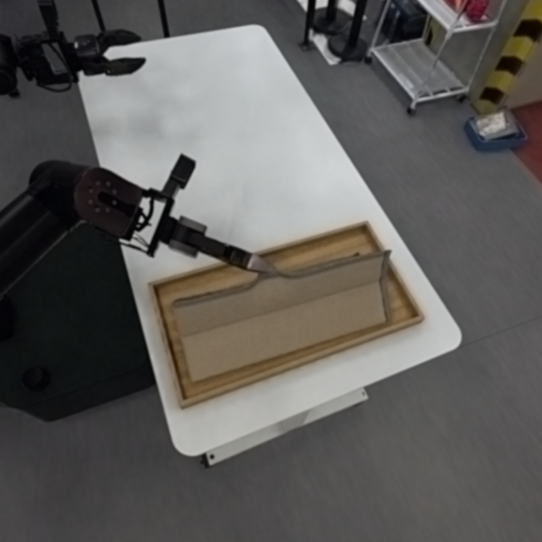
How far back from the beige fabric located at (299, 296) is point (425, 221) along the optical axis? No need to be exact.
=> 1.2 metres
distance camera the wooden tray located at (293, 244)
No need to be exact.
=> 0.9 metres
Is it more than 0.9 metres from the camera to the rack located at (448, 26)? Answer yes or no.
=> yes
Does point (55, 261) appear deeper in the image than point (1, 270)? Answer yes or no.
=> yes
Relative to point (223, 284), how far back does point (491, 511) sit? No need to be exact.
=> 0.5 metres
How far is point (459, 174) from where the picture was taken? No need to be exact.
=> 2.2 metres
